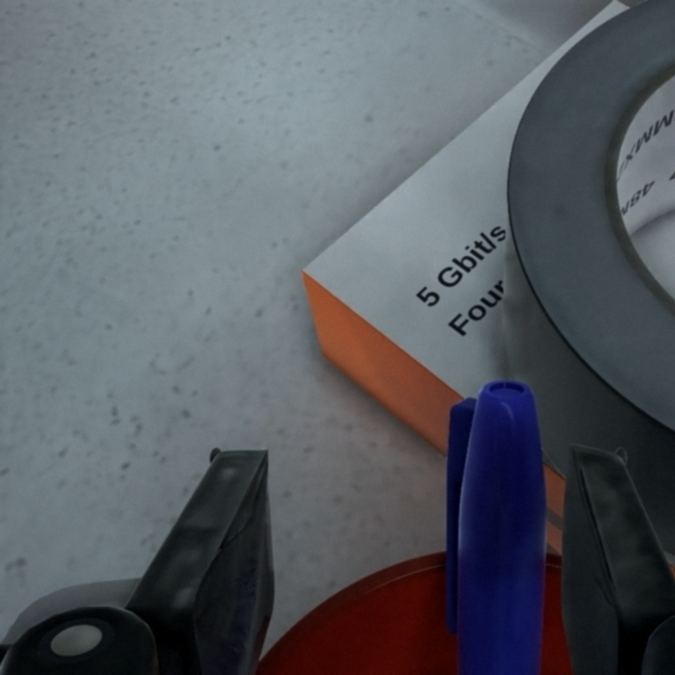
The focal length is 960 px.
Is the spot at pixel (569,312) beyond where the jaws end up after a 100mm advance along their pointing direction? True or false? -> false
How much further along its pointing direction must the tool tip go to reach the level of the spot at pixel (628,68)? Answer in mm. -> 86mm
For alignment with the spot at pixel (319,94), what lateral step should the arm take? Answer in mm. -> left: 39mm
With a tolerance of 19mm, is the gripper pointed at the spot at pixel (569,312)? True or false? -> false
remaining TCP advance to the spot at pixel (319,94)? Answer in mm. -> 214mm
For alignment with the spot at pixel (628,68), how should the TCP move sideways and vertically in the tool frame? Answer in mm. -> right: 40mm, then up: 55mm
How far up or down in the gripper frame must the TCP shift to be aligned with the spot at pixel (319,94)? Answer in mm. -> up: 43mm
